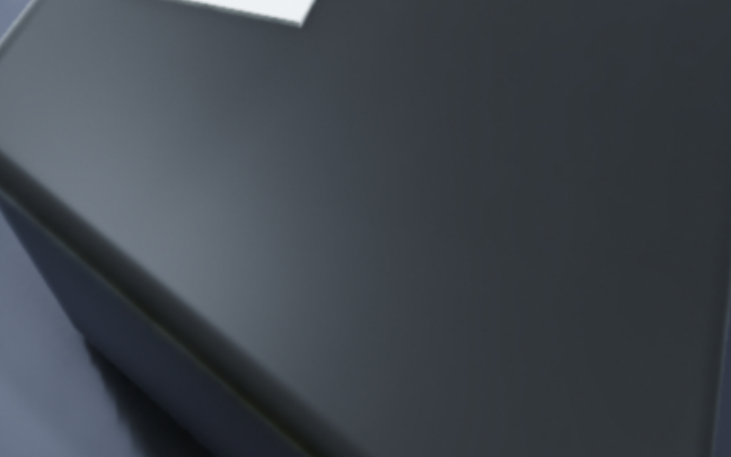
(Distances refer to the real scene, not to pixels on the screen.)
From the point at 109,243 to the point at 484,366 it is 0.042m.
In camera coordinates, the black box seen at 496,373 has a depth of 0.081m.
Measured from the camera, the point at 253,281 is 0.087m away.
The actual distance between the point at 103,262 and the point at 329,158 is close to 0.028m.
Looking through the camera, the point at 329,158 is about 0.096m away.
The point at 707,167 and the black box seen at 496,373 are 0.036m apart.
